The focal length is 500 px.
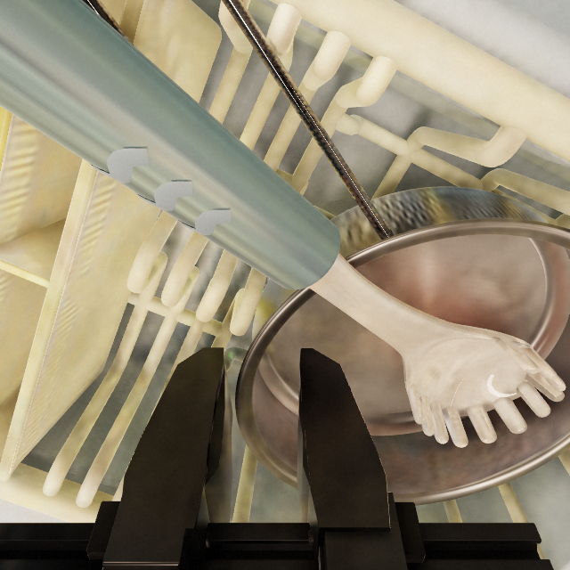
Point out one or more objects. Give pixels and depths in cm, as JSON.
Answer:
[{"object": "pasta fork", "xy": [214, 178], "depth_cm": 6.5}]

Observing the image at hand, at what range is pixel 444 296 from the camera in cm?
14.0

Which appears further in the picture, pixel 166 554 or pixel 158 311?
pixel 158 311

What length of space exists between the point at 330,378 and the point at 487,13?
7.2cm

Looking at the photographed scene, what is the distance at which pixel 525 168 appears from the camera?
140 millimetres

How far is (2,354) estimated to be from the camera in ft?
0.39

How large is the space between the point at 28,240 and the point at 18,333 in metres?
0.03

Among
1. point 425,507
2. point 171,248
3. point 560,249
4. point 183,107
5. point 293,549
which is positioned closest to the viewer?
point 183,107

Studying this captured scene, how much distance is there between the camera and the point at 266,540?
0.290ft

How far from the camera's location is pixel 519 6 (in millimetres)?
115

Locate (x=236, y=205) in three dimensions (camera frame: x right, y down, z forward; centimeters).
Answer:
(-0.7, -1.1, 6.8)

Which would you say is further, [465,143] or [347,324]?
[347,324]

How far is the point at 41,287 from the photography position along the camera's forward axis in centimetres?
12.1

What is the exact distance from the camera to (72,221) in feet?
0.29

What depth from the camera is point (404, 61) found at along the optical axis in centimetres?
7.4

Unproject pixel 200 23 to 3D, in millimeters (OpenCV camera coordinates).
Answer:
(-16, -50, 95)

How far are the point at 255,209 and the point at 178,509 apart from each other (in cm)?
5.1

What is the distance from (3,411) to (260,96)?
10.2 centimetres
